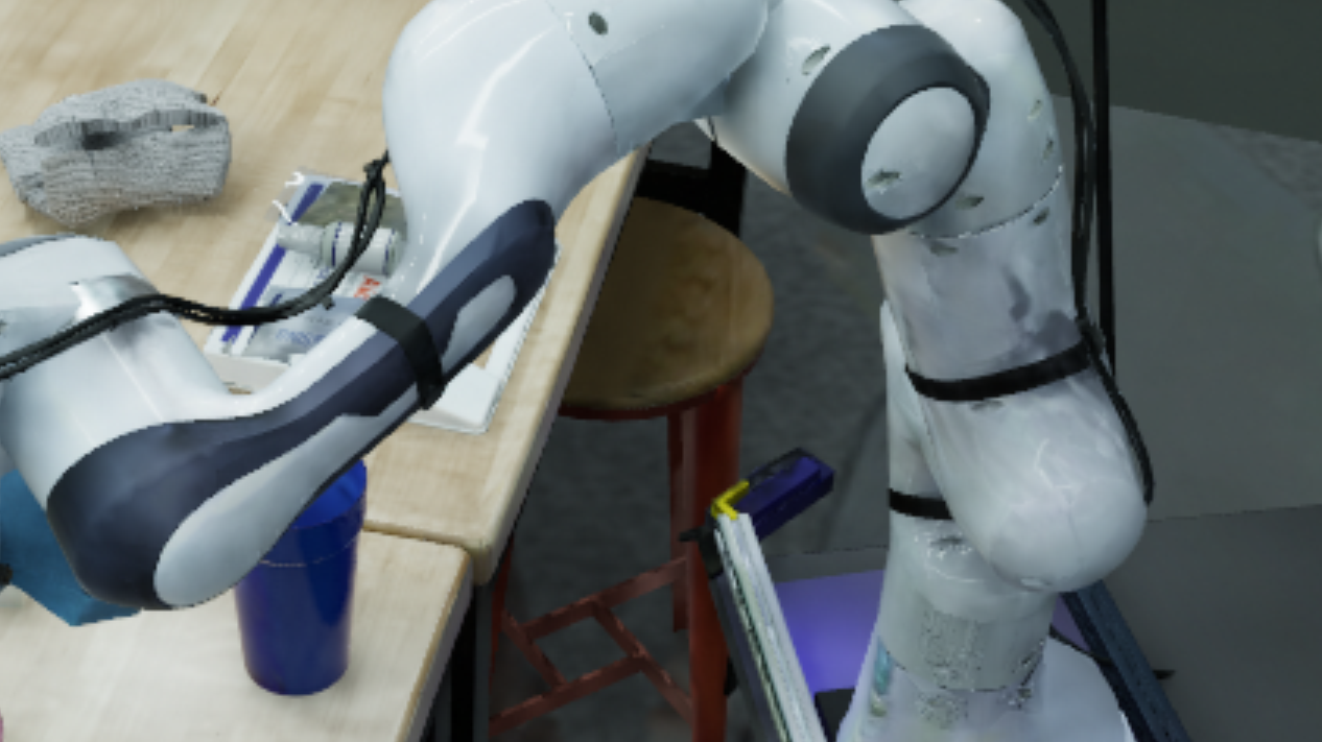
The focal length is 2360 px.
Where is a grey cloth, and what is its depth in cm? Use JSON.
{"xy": [73, 151], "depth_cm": 172.2}
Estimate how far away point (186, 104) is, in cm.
176.4
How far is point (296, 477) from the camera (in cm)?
101.8
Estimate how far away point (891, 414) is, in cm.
147.8
